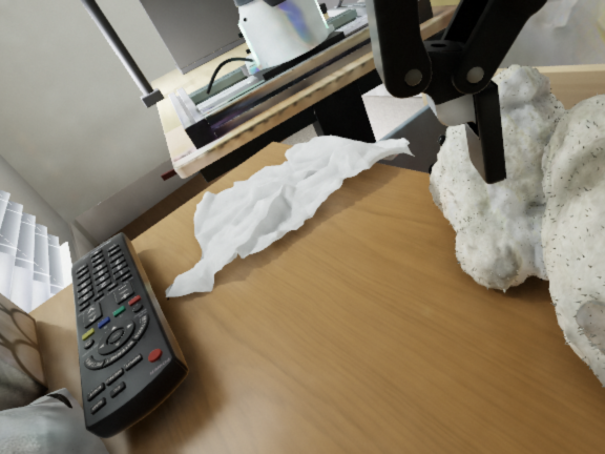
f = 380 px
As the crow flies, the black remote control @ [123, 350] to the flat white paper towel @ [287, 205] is 15.5 cm.
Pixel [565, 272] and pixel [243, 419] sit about 15.3 cm from each other.
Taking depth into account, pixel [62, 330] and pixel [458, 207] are 31.4 cm apart.
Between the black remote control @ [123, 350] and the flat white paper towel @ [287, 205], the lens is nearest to the black remote control.
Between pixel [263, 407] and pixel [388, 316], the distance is 7.5 cm.
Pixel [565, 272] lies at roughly 12.4 cm from the camera.
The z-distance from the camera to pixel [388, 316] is 19.5 cm.
